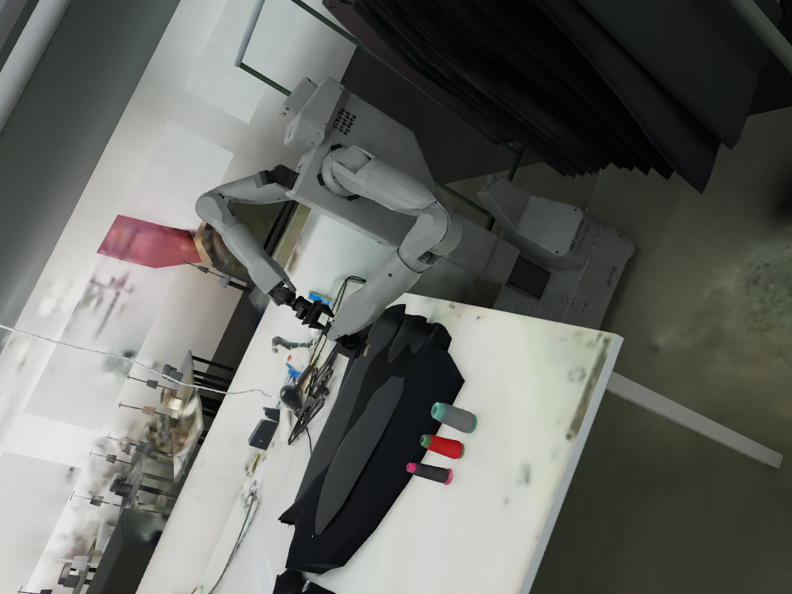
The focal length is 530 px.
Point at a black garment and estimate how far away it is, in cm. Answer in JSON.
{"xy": [388, 398], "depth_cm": 160.7}
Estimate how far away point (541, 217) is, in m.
2.091
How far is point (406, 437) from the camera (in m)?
1.456
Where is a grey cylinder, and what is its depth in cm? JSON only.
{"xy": [463, 418], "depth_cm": 126.3}
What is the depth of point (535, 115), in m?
1.423
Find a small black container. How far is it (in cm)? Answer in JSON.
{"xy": [260, 433], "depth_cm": 259.7}
